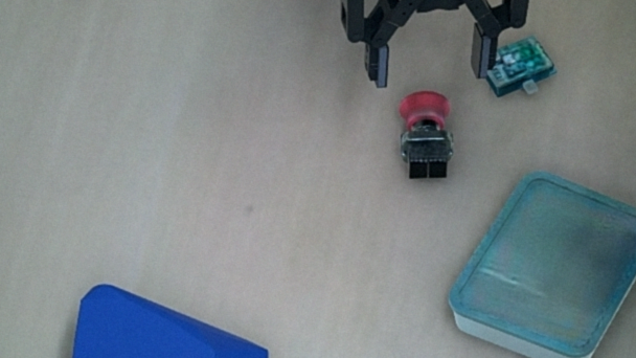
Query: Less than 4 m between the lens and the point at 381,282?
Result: yep
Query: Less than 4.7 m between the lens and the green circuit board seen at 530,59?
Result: yep
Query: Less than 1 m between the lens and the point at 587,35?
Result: nope
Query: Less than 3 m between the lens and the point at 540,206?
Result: yep
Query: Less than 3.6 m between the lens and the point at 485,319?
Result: yep
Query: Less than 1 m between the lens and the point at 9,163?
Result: nope
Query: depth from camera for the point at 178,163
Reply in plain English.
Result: From the lens, the point at 178,163 is about 2.22 m away.
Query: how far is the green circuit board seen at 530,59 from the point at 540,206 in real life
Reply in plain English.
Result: Measured in 3D, the distance from the point at 540,206 to the green circuit board seen at 530,59 is 0.16 m.
